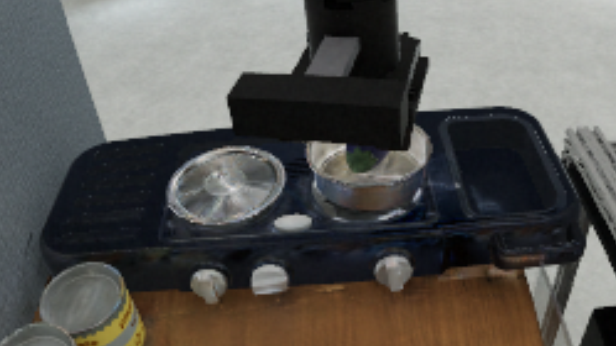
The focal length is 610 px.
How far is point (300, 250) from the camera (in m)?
0.463
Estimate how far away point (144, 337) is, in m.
0.461
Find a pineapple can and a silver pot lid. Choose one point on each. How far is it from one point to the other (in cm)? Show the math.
Pineapple can: at (124, 332), depth: about 42.9 cm
Silver pot lid: at (238, 179), depth: about 50.5 cm
Offset in the image plane: about 13.9 cm
Depth offset = 50.5 - 42.9 = 7.6 cm
Total distance = sqrt(offset in the image plane^2 + depth offset^2) = sqrt(13.9^2 + 7.6^2) = 15.8 cm
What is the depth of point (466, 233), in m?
0.457
